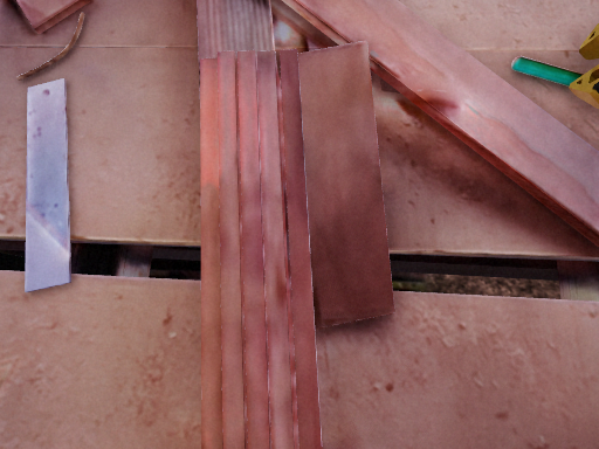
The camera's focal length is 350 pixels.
Operator: Tell me how far into the scene the spot at x=59, y=85 sits, measured from the camera.
Robot: around 334 mm
Operator: From the camera's point of view, is the flat metal strip @ x=49, y=166 or the spot at x=341, y=269 farther away?
Robot: the flat metal strip @ x=49, y=166
Operator: Relative to the camera, is the spot at x=486, y=123 farther off than the spot at x=246, y=190?
Robot: yep
Operator: Depth reading at the green stick @ x=552, y=70?
Robot: around 306 mm
Operator: Depth of the spot at x=123, y=165 from the viewer?
Robot: around 315 mm
Operator: Depth to the spot at x=580, y=332, please.
Robot: around 263 mm
Operator: distance from camera to the spot at x=208, y=172?
Robot: around 185 mm
